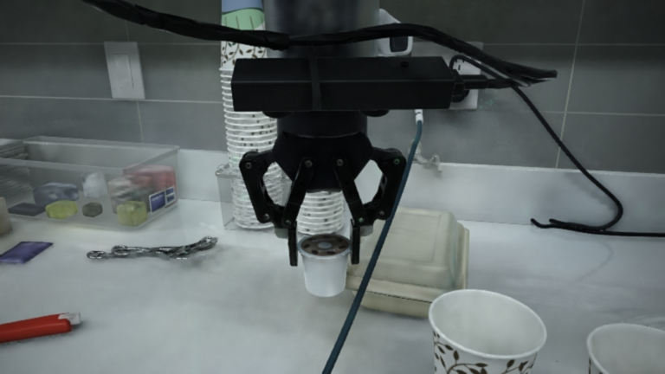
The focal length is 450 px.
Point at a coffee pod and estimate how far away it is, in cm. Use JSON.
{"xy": [321, 256], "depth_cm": 39.2}
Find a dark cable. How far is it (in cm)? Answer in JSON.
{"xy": [358, 296], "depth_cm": 44.7}
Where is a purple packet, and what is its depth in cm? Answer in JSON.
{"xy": [19, 254], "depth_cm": 70.2}
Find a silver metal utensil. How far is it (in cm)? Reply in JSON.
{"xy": [175, 250], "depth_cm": 70.0}
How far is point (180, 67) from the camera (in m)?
0.873
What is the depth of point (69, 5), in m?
0.880
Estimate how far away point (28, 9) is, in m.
0.902
